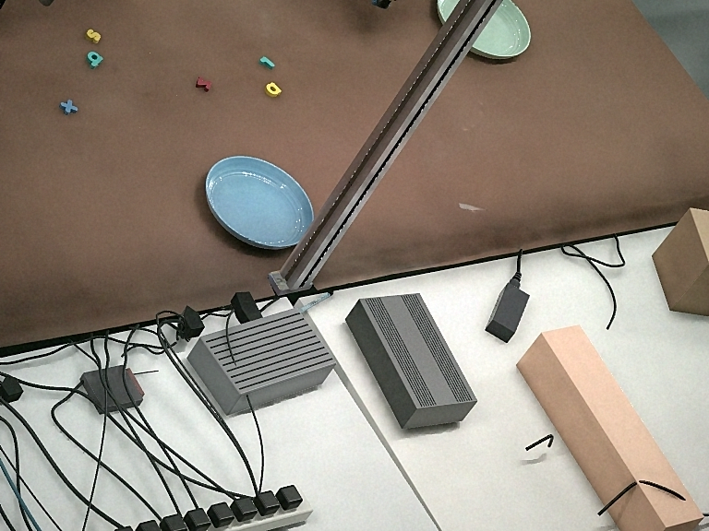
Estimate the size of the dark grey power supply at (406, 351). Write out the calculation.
Actual size: about 23.7 cm
Endpoints: (378, 296), (443, 422)
Size in pixels = sqrt((443 - 378)^2 + (422 - 296)^2) = 142 px
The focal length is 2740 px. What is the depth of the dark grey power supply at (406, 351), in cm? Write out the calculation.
Depth = focal length * actual size / size in pixels = 2740 * 23.7 / 142 = 457.3 cm
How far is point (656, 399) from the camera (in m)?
4.770
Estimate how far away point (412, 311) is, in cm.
454.1
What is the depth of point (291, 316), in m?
4.415
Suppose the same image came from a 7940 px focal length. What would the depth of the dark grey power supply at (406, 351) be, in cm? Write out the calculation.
Depth = focal length * actual size / size in pixels = 7940 * 23.7 / 142 = 1325.2 cm
